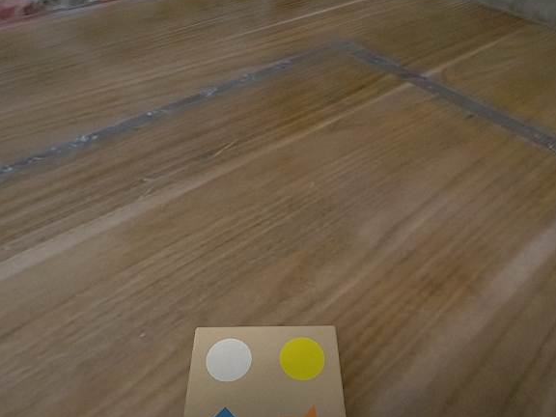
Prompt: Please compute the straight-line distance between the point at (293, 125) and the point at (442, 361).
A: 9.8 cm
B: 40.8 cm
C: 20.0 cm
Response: C

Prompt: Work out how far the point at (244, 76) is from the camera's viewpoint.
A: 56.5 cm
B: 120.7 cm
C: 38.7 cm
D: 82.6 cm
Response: C

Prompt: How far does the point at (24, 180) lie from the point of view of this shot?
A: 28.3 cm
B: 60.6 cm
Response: A

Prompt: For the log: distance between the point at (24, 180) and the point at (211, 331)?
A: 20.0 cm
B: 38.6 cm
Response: A

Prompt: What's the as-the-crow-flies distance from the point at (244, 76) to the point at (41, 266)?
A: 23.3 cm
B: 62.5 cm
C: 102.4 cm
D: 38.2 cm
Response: A

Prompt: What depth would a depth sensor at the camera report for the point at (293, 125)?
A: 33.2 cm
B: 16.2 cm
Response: A

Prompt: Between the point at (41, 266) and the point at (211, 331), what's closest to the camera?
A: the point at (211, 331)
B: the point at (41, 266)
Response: A

